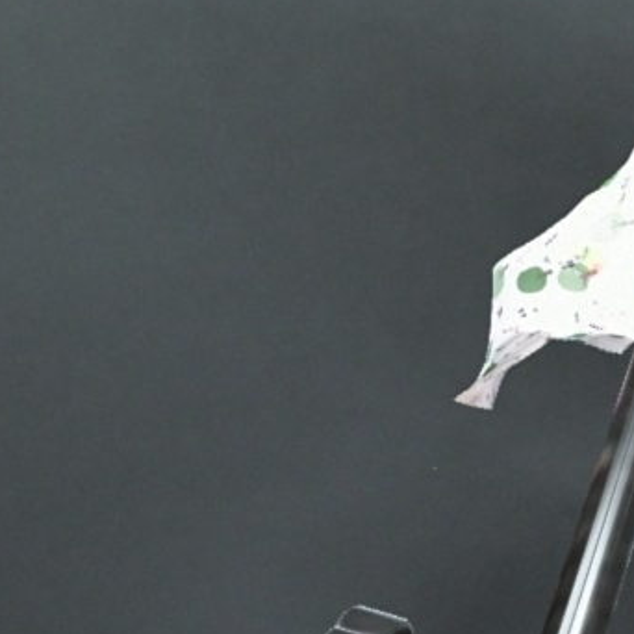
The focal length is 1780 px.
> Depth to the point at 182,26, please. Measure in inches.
38.8 in
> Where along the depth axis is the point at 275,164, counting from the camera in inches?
36.6 in
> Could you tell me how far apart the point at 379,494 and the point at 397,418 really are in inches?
1.6 in
